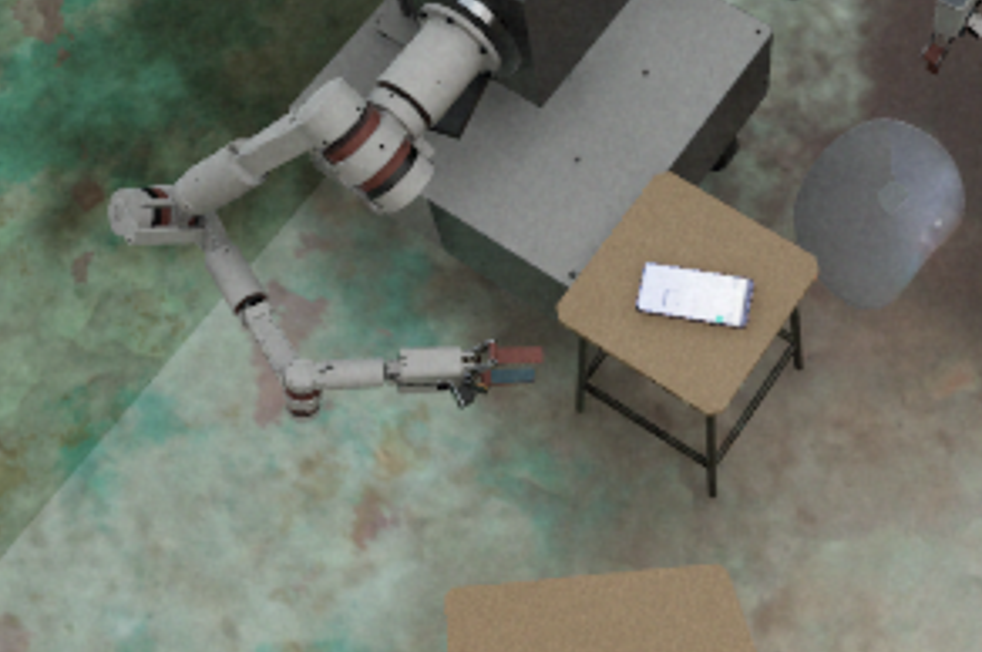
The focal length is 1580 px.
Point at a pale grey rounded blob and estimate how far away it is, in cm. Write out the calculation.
Location: (886, 199)
Opposite edges: (817, 160), (929, 254)
Apparent span = √((929 - 817)² + (254 - 160)²) = 146 px
Actual span ≈ 25.9 cm
Distance from the camera = focal length × actual span / apparent span = 1580 × 25.9 / 146 = 280.3 cm
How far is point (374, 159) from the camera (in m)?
1.993
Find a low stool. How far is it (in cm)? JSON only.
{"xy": [691, 216], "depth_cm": 236.2}
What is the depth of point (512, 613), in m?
2.019
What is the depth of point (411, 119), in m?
2.025
